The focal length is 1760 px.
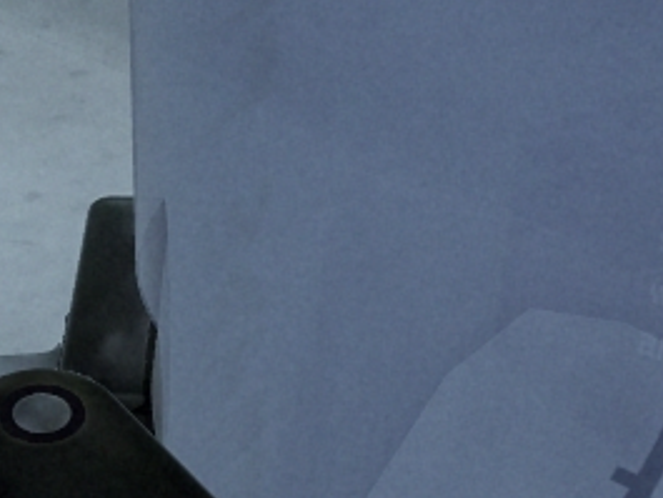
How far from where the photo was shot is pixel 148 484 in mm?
113

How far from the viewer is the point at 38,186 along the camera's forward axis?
17.03 inches

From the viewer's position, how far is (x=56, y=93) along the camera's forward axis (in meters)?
0.461

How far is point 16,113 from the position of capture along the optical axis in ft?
1.486

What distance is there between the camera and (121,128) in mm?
453

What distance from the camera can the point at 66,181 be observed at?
43.5 cm

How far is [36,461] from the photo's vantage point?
0.115 metres

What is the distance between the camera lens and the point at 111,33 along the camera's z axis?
472 millimetres
